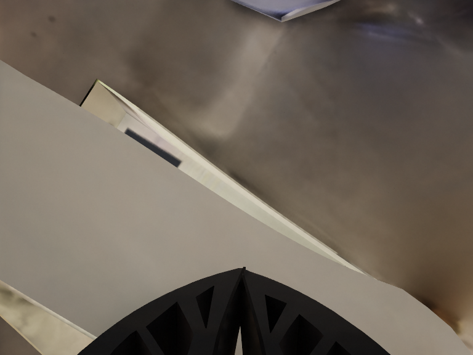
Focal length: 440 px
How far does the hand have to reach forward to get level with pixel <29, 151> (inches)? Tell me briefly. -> Roughly 1.4 in ahead of the tips.
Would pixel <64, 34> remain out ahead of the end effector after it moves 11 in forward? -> No
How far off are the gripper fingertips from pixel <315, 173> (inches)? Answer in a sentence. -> I estimate 6.9 in.
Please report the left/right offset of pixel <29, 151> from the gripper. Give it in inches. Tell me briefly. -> Just about 2.7 in to the left.
